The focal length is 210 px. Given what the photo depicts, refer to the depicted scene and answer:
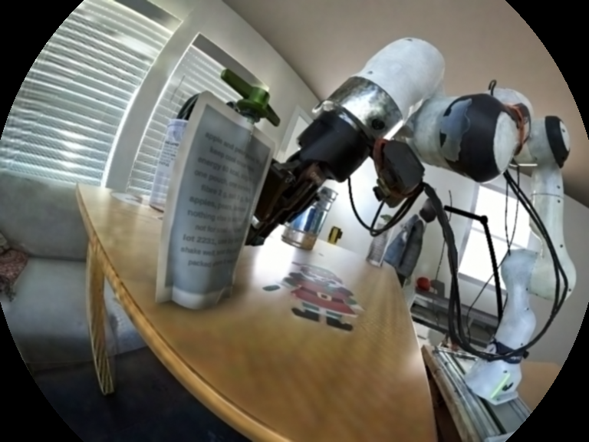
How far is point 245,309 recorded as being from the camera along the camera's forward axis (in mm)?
121

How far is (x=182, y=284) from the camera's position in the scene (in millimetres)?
96

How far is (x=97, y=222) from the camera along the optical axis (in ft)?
0.456

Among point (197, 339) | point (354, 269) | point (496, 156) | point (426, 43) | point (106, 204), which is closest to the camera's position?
point (197, 339)

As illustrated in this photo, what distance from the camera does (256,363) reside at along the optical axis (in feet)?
0.252

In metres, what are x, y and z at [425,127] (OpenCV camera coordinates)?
(0.153, -0.109, 0.197)

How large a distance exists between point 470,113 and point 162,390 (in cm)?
84.1

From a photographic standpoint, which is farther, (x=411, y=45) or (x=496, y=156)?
(x=411, y=45)

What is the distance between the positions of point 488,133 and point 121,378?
885mm

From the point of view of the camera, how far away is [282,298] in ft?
0.509

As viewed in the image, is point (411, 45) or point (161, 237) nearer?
point (161, 237)

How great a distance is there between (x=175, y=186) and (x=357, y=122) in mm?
179

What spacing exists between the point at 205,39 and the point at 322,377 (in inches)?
72.95

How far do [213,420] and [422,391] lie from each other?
23.90 inches

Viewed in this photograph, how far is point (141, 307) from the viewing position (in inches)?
3.10

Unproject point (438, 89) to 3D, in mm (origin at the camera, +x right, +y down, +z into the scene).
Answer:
(194, -177, 197)

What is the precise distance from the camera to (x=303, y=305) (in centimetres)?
15.4

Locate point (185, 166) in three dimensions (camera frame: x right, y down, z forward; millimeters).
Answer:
(-50, -25, 84)

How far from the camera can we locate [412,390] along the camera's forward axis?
72mm

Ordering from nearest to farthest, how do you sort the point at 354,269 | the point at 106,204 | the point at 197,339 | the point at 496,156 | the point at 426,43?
the point at 197,339
the point at 496,156
the point at 426,43
the point at 106,204
the point at 354,269

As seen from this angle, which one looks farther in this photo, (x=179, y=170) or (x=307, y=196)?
(x=307, y=196)

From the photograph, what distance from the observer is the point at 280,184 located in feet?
0.596
